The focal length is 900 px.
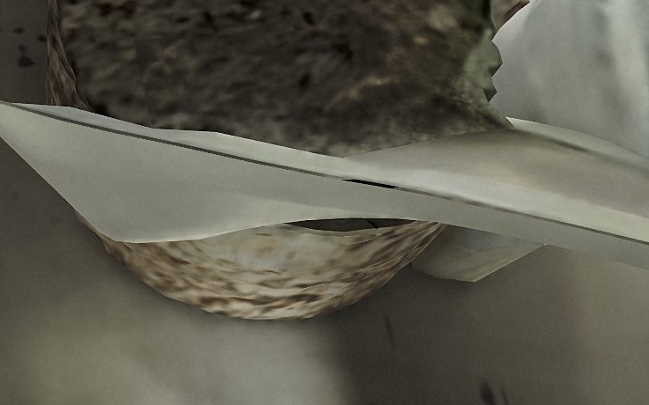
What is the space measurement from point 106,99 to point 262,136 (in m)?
0.06

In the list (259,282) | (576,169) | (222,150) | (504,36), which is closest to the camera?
(222,150)

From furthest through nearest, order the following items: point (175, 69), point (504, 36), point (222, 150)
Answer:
point (504, 36), point (175, 69), point (222, 150)

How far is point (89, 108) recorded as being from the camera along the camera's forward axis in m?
0.35

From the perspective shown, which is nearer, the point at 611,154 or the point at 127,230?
the point at 127,230

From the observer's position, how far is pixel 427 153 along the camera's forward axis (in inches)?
13.24

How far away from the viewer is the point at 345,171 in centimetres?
20.8

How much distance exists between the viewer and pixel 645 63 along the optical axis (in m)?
0.35

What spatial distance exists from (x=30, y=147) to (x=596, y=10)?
0.24m

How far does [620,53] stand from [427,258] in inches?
5.72

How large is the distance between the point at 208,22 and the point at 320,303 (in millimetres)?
141

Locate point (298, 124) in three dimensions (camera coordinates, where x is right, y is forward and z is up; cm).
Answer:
(-1.0, 34.4, 3.0)

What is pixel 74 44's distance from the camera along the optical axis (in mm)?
344

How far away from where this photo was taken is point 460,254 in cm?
42.0

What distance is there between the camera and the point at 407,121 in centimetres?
35.6

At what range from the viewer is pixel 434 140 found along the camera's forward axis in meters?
0.35

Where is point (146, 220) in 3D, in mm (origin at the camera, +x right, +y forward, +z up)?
(-50, 254, -5)

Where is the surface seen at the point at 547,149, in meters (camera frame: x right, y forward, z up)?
(0.086, 0.345, 0.021)

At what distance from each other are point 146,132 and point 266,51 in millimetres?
149

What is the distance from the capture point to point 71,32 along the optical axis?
1.138ft

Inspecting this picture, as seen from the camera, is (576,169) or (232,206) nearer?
(232,206)

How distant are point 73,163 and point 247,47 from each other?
14.5 centimetres

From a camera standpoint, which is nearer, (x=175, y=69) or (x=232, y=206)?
(x=232, y=206)
